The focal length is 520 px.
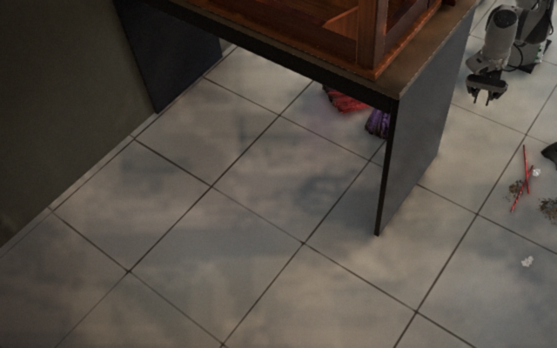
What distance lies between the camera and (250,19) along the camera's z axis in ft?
3.930

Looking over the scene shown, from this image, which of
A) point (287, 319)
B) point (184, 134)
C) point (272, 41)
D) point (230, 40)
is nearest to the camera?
point (272, 41)

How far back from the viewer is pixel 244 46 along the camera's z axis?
1418 mm

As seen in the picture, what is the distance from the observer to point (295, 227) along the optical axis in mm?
1725

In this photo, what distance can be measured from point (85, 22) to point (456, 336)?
4.785 feet

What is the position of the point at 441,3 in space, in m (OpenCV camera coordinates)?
(0.376, -0.394, 1.205)

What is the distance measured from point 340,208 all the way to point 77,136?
0.947 m

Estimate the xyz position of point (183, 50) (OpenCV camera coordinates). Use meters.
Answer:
(-0.371, -0.483, 2.033)

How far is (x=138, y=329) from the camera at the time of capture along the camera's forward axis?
61.54 inches

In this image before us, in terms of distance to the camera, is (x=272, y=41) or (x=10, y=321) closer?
(x=272, y=41)

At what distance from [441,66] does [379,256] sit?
618 millimetres

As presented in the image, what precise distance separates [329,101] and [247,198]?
0.539m

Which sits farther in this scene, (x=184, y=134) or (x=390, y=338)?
(x=184, y=134)

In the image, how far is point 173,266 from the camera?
167.8 cm

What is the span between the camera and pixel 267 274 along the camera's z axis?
163.3 centimetres

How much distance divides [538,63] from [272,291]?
1.382 meters

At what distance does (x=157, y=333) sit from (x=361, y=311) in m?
0.609

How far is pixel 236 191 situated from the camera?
1831 mm

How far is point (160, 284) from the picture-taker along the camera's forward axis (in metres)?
1.644

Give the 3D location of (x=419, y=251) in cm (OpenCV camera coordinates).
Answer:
(43.9, 24.4, 163.4)

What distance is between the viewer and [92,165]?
1.953 m

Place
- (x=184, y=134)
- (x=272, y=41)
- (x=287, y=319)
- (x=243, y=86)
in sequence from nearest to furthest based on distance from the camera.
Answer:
(x=272, y=41) → (x=287, y=319) → (x=184, y=134) → (x=243, y=86)

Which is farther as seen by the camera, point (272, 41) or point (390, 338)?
point (390, 338)
